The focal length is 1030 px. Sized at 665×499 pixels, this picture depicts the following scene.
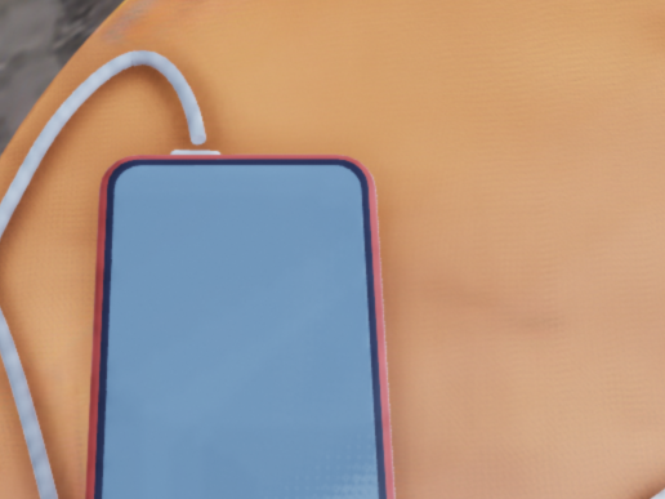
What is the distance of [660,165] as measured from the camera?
0.351 meters

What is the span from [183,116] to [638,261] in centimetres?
15.3

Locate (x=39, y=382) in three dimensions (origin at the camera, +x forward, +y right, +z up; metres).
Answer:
(0.301, -0.088, -0.040)

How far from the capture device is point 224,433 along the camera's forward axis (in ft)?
0.850

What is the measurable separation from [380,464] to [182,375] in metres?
0.055

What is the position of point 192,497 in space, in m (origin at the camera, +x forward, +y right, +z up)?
(0.252, -0.035, -0.061)

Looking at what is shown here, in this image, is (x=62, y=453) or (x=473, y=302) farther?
(x=473, y=302)

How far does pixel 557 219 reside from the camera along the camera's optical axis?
1.113 ft

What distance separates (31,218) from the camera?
1.055 feet

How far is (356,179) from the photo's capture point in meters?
0.291

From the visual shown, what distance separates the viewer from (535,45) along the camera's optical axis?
0.365 meters

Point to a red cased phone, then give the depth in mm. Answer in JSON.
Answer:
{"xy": [271, 281], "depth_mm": 277}

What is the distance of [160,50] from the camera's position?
0.351 meters

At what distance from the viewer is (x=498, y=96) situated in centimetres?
35.6

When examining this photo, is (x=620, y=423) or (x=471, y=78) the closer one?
(x=620, y=423)

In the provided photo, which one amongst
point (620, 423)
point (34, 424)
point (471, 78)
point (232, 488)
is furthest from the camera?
point (471, 78)

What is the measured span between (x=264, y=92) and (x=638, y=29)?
0.432 ft

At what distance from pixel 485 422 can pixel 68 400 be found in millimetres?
124
